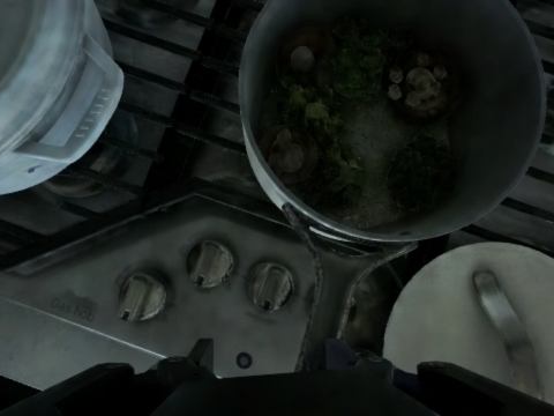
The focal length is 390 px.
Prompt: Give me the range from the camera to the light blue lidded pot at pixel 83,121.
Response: about 24.9 cm

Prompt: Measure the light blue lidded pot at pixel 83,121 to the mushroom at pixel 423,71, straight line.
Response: about 26.0 cm

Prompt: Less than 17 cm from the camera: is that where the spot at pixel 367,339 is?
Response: no

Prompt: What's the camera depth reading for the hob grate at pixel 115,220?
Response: about 34.4 cm

